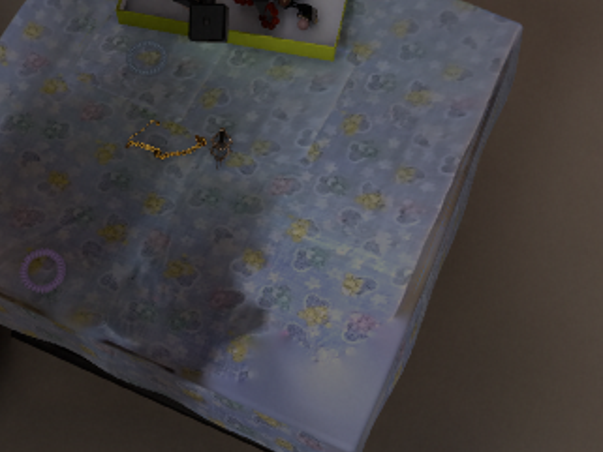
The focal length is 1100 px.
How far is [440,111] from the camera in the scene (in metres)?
1.378

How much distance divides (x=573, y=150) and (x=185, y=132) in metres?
0.844

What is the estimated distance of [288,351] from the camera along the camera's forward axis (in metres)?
1.242

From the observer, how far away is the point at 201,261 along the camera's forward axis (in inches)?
50.57

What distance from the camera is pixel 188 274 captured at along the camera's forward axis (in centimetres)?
127.7

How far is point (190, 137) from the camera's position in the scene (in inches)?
53.22

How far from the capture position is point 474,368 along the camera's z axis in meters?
1.757

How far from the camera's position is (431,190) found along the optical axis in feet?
4.369

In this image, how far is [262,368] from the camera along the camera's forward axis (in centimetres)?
123.3

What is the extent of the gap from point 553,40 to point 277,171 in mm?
890

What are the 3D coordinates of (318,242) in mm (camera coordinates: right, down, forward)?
(20, 20, 1299)

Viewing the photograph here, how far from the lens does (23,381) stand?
1727 mm

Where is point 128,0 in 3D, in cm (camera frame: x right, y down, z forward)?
(-22.5, -29.4, 143.2)

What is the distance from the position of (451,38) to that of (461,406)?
24.06 inches

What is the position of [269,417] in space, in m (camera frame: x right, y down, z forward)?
(-0.035, 0.211, 1.219)
